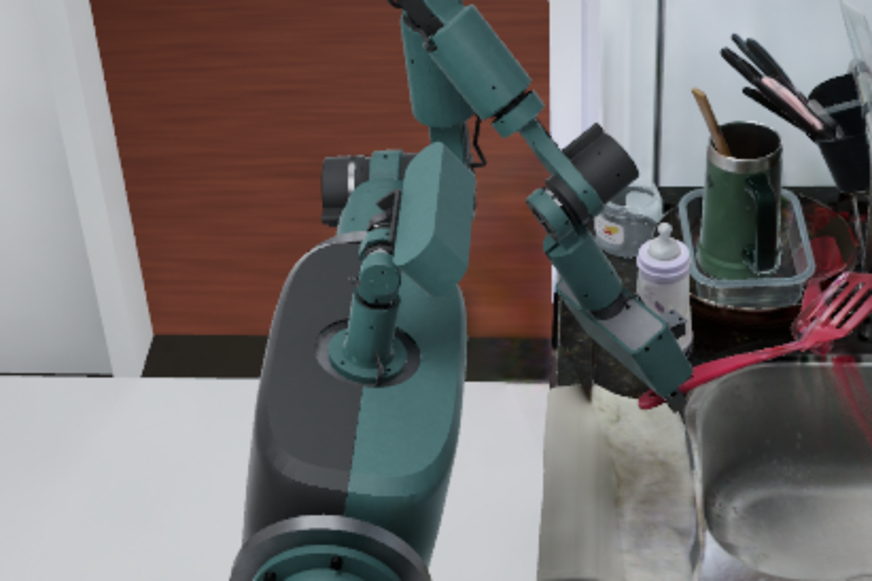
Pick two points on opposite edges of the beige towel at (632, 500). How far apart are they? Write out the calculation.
Physical span: about 16.4 cm
Edges: (541, 500), (695, 500)
Span in pixels = 695 - 541 = 154 px
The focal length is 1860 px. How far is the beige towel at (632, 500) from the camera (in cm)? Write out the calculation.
Depth = focal length * physical span / span in pixels = 1860 * 16.4 / 154 = 198.1 cm
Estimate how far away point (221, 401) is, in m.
3.536
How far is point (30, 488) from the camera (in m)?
3.381
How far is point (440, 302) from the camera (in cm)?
165.4
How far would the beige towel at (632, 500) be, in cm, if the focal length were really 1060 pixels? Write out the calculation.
Depth = focal length * physical span / span in pixels = 1060 * 16.4 / 154 = 112.9 cm
